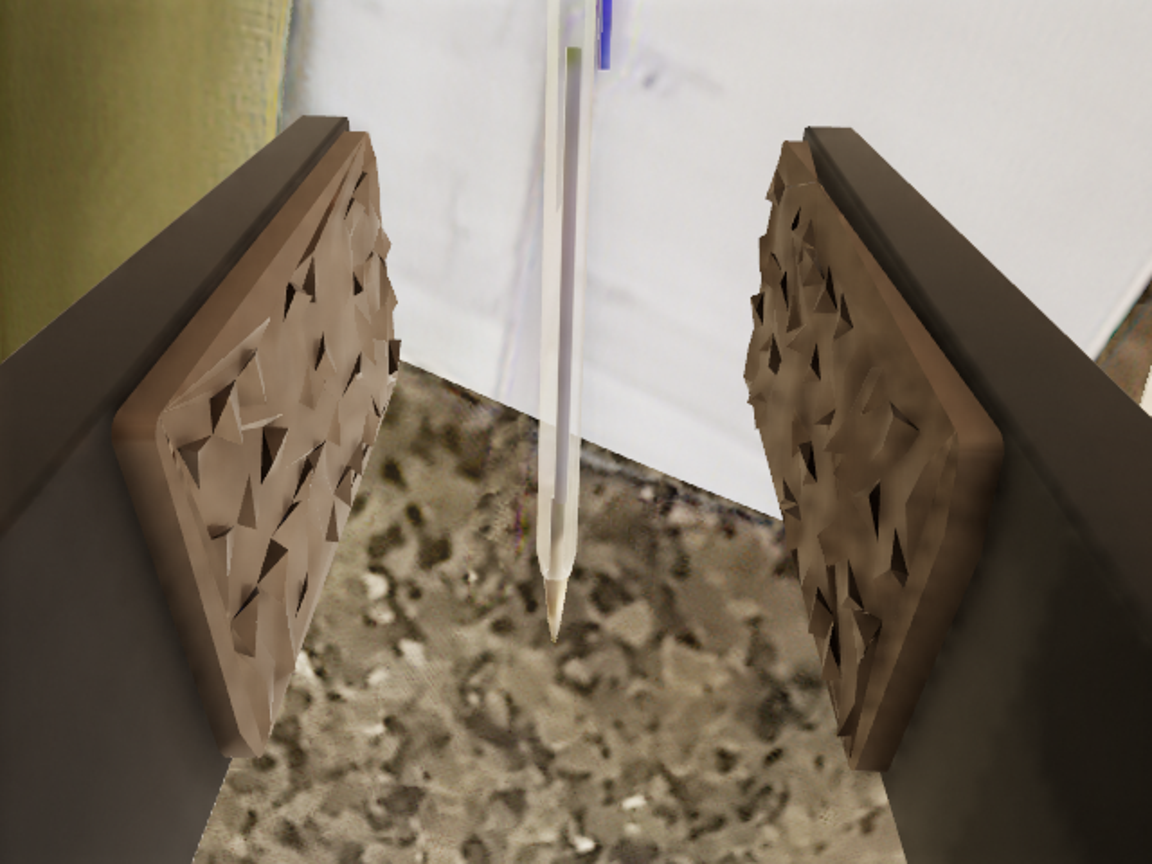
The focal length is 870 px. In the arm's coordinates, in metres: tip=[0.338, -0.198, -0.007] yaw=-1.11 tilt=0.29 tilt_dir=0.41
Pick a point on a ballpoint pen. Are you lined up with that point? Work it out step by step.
Ballpoint pen: pixel (566, 213)
Going straight down, the gripper lands at: (573, 209)
Offset right in the image ≈ -0.001 m
Offset up in the image ≈ 0.000 m
Image right, in the arm's axes = (cos(yaw), sin(yaw)) = (cos(-1.11), sin(-1.11)) = (0.445, -0.896)
Image up, in the arm's axes = (-sin(yaw), cos(yaw)) = (0.896, 0.445)
Move = offset right × image right + offset up × image up = -0.001 × (0.445, -0.896) + 0.000 × (0.896, 0.445) = (0.000, 0.001) m
New position = tip + move = (0.338, -0.198) + (0.000, 0.001) = (0.338, -0.197) m
Length of the move = √(0.000² + 0.001²) = 0.001 m
Lined up (within 0.02 m)? 0.001 < 0.02, so yes
